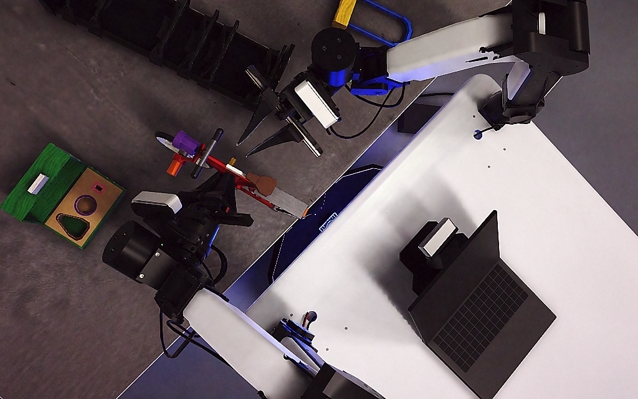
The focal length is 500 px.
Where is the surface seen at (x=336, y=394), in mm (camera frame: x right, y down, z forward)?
(16, 176, 452)

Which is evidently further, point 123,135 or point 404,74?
point 123,135

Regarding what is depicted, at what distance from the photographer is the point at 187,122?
869 millimetres

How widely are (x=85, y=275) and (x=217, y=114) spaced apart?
1.144ft

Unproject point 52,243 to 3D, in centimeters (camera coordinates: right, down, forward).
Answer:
(-43.5, 7.2, 81.4)

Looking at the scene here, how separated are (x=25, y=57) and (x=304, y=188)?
511 mm

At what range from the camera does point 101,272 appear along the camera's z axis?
0.827 m

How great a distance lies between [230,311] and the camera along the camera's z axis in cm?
54.3

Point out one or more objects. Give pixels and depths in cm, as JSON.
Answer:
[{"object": "laptop", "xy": [491, 338], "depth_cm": 93.9}, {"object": "shackle", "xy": [408, 32], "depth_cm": 95.0}, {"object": "saddle", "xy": [266, 189], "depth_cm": 67.9}, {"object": "case", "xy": [86, 212], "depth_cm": 81.6}]

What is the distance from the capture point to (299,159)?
90.6 cm

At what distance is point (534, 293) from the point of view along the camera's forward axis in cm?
96.5

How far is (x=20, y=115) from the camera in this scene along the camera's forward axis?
2.674 ft

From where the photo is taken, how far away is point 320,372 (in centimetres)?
45.9

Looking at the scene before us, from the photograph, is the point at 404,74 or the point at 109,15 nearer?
the point at 404,74

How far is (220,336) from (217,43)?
0.543m

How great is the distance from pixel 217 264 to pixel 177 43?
0.390 metres

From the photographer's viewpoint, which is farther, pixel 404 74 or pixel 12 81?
pixel 12 81

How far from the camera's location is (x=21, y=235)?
2.643ft
